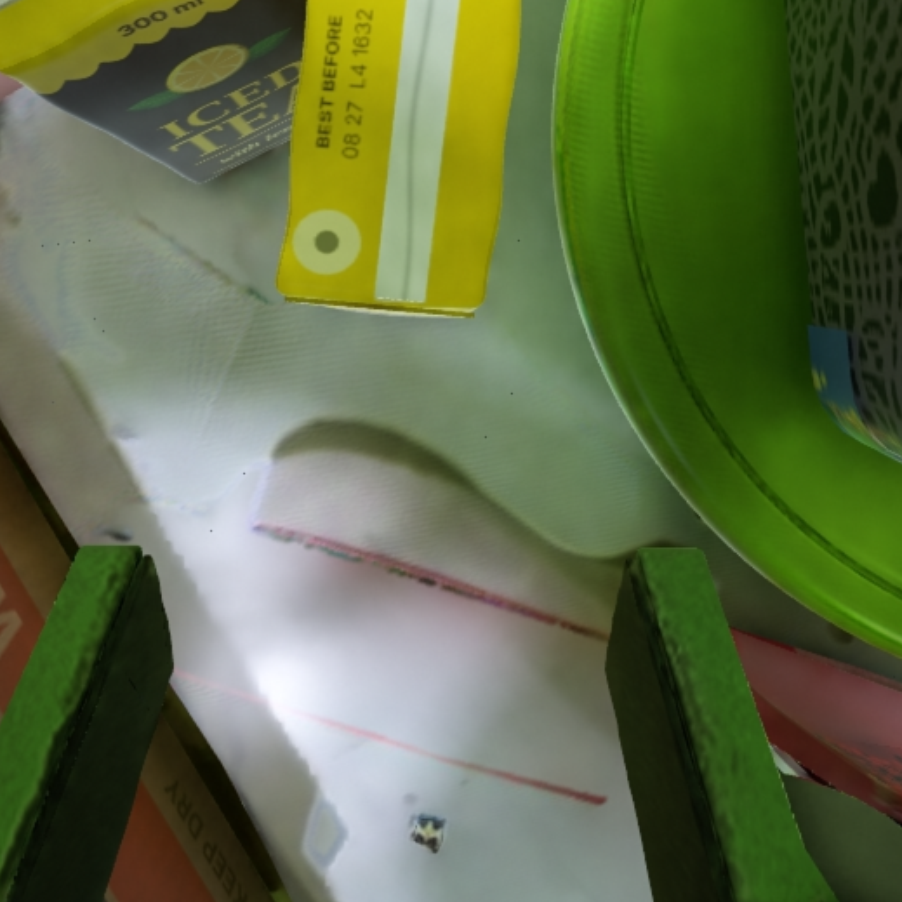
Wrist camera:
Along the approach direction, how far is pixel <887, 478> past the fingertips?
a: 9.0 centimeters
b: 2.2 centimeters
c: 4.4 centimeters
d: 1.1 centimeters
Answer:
a
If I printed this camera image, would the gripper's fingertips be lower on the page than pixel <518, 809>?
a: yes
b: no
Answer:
b
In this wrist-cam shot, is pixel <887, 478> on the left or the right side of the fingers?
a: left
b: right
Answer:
b
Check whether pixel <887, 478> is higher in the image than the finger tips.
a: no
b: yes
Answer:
b
